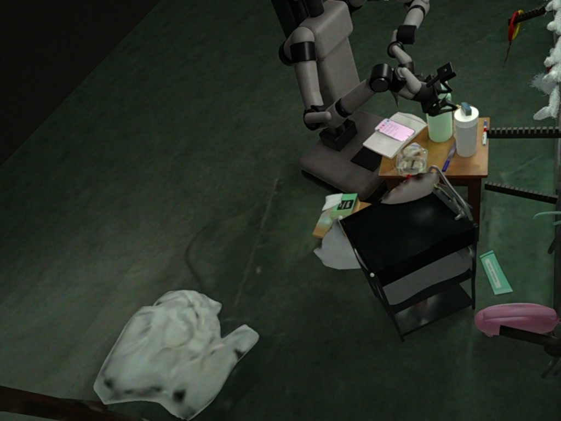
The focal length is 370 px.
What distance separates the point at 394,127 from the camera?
1.51 m

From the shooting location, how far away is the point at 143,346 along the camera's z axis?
1749 mm

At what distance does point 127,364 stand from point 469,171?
5.403 ft

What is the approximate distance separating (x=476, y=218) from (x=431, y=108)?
0.59 m

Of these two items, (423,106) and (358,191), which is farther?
(358,191)

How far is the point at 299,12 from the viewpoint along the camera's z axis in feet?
4.71

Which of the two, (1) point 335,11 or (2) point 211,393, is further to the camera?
(2) point 211,393

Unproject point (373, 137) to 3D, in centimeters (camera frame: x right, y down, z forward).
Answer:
(38.4, -30.0, 153.8)

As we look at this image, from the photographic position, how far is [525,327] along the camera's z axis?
1203 mm

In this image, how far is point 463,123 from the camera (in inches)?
47.34

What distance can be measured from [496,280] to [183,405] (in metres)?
1.43

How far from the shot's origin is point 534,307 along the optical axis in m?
1.16

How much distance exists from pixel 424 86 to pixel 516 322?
797 mm

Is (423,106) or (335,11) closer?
(423,106)

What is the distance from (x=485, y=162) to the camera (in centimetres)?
128.5

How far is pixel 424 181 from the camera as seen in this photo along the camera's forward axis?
110.2 centimetres

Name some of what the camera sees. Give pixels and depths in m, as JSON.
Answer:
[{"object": "clear plastic container", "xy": [413, 163], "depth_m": 1.363}, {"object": "white notebook", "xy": [412, 121], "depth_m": 1.508}]

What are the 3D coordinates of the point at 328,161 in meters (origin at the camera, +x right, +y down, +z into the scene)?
(0.251, -0.257, 1.949)
